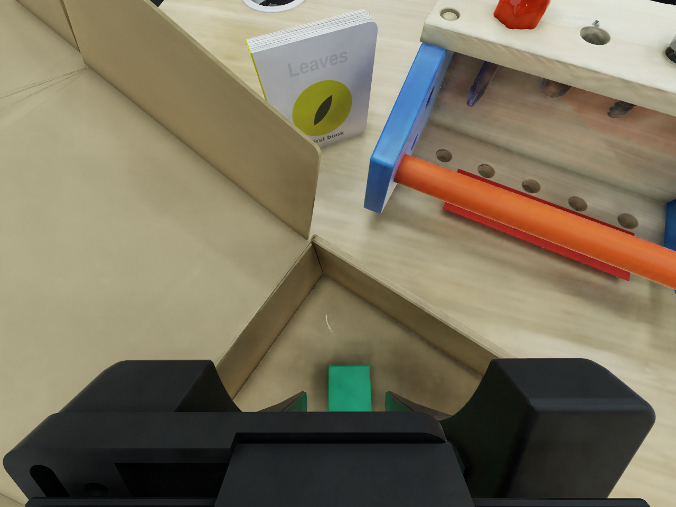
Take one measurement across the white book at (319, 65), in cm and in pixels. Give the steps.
Physical span: about 9.9 cm
Edge pixels: (308, 23), (339, 141)
Span in the image = sqrt((339 - 308)^2 + (141 - 23)^2) = 122 px
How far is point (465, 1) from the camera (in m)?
0.145
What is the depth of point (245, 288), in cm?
13.9
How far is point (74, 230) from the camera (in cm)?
12.1
